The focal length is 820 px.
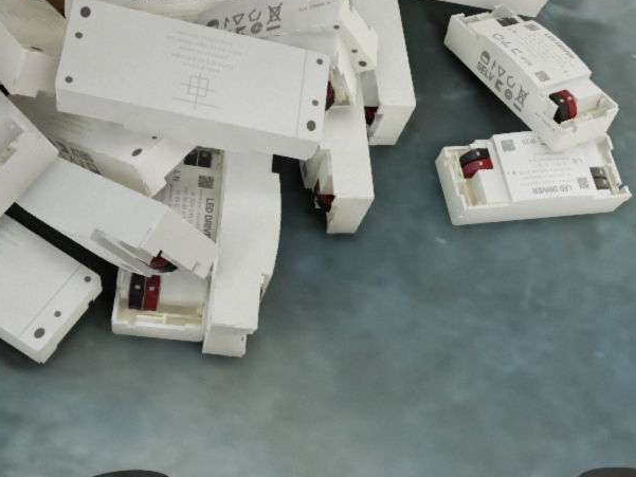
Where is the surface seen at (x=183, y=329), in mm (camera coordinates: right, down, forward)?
(-53, 36, 330)

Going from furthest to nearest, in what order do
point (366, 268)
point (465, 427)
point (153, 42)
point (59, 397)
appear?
point (366, 268) > point (465, 427) > point (59, 397) > point (153, 42)

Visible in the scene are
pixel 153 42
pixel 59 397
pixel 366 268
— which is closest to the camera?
pixel 153 42

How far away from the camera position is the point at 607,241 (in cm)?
40.9

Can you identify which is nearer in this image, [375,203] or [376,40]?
[376,40]

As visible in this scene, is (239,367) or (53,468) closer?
(53,468)

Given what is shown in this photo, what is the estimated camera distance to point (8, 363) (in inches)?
12.78

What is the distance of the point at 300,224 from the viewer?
376 mm

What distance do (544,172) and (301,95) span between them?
145 millimetres

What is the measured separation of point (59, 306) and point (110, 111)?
0.251ft

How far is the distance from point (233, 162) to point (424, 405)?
0.132m

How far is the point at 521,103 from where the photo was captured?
1.306 feet

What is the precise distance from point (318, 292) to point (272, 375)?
44mm

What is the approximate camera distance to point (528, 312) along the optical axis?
0.382m

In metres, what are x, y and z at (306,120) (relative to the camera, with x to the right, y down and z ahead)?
(-0.004, -0.043, 0.299)

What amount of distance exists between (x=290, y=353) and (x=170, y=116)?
0.378 ft

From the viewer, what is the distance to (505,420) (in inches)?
14.03

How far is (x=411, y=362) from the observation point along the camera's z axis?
0.359 meters

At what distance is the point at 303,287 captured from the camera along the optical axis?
364mm

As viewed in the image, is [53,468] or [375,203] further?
[375,203]

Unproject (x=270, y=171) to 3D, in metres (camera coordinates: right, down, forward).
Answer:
(-0.020, -0.028, 0.344)

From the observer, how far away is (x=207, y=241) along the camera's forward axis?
0.298 meters

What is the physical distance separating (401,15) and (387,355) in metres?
0.192
